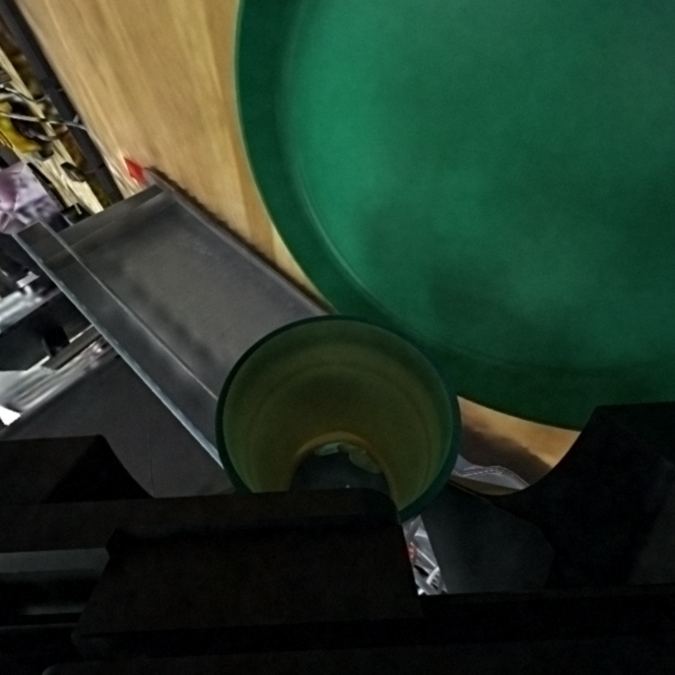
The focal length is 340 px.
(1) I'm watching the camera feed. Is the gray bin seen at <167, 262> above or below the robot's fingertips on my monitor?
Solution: In the photo, the gray bin seen at <167, 262> is above the robot's fingertips.
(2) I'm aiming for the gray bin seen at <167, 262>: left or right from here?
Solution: I'm going with left.
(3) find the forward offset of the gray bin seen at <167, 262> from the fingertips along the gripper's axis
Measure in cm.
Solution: 15.4 centimetres ahead.
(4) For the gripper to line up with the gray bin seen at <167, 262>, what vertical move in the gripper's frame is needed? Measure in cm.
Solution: You need 4.9 centimetres up.
